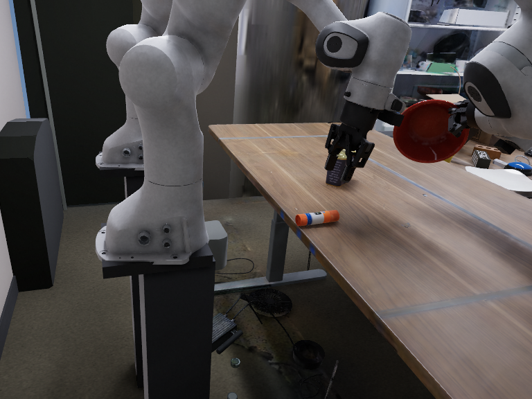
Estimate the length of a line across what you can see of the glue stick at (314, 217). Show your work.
Actual size ≈ 8.3 cm
Edge pixels: (295, 220), (330, 216)
Apparent size = sqrt((330 - 295)^2 + (220 - 216)^2) = 35 px
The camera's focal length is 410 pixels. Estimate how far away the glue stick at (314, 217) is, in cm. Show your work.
Depth = focal length * actual size / apparent size = 410 * 8.3 / 35 = 97.2 cm
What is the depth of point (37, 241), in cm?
197.3
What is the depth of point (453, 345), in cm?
62.4
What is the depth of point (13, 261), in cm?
198.2
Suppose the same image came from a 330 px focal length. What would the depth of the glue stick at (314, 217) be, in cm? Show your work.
Depth = focal length * actual size / apparent size = 330 * 8.3 / 35 = 78.3 cm
